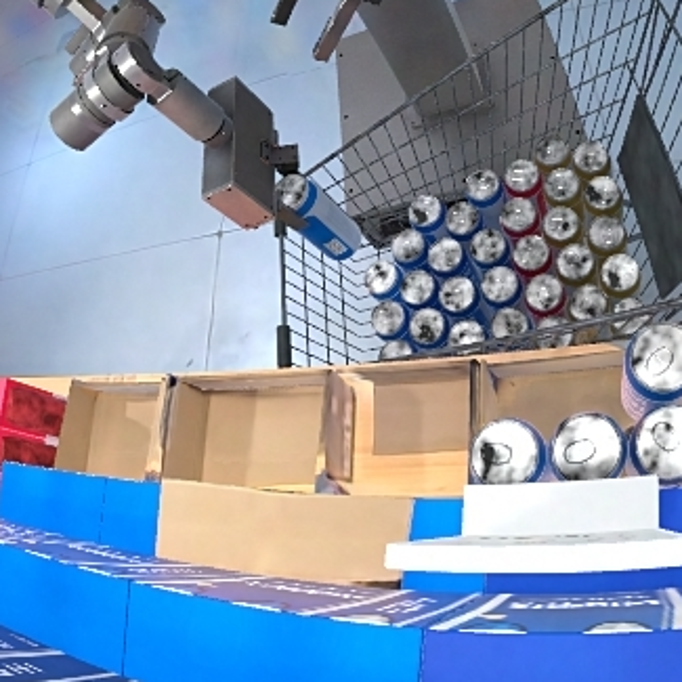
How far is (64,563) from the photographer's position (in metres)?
0.404

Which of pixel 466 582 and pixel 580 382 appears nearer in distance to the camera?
pixel 466 582

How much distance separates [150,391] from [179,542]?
32.7 cm

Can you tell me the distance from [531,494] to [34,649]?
1.252 feet

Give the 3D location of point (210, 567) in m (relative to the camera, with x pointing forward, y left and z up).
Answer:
(0.531, 0.116, -0.210)

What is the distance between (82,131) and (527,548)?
0.543 m

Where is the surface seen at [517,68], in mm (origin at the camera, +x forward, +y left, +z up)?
(1167, -381, 564)

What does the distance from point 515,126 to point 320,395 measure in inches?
28.86

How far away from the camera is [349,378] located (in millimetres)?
694

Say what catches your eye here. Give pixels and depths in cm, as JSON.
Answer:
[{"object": "grey wire shopping cart", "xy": [676, 227], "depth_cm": 71.8}, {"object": "tall blue can", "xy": [301, 198], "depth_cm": 76.4}]

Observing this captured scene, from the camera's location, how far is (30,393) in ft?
2.509

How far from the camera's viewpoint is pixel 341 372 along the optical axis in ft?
2.187

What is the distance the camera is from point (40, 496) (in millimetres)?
655

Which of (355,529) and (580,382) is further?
(580,382)

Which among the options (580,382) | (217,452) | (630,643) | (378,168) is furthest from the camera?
(378,168)

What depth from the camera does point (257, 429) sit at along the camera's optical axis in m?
0.753

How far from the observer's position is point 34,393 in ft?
2.539

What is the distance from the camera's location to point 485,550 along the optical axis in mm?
270
